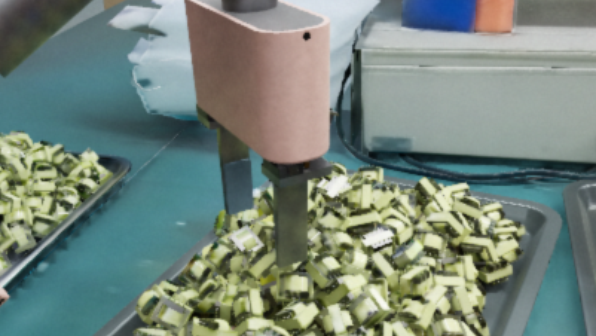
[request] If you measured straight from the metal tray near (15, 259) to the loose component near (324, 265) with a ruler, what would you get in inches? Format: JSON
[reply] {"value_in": 13.3}
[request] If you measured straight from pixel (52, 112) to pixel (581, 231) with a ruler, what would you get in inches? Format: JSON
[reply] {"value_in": 29.0}
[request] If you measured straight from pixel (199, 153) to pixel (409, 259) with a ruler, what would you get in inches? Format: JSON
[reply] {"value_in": 15.4}
